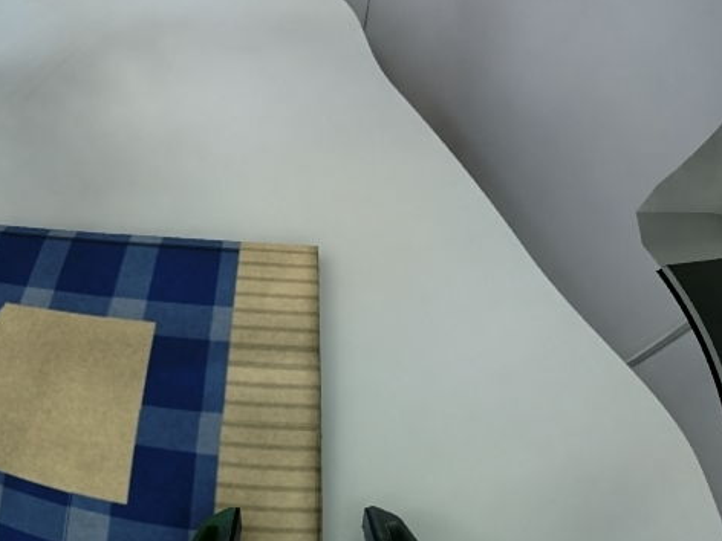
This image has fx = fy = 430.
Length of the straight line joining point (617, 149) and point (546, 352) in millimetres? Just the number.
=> 120
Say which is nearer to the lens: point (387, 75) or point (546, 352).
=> point (546, 352)
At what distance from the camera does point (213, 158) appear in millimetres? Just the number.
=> 201
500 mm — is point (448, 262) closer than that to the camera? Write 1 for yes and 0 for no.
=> 1
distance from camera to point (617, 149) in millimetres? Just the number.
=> 204
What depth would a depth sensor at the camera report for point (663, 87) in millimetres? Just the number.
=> 165
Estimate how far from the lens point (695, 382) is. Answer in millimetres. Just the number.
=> 185
